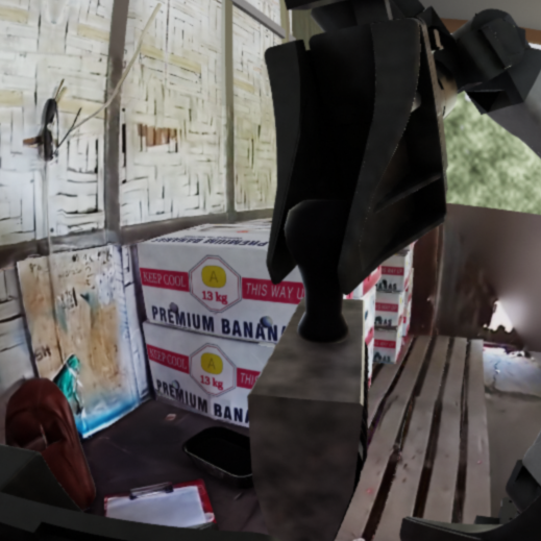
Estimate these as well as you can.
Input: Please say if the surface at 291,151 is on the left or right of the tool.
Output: left
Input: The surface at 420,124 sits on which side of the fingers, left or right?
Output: right
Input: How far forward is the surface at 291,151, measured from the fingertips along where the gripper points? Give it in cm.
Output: 7.8
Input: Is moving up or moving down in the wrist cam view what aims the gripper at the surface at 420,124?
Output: up
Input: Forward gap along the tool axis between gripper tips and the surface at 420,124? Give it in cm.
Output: 7.4
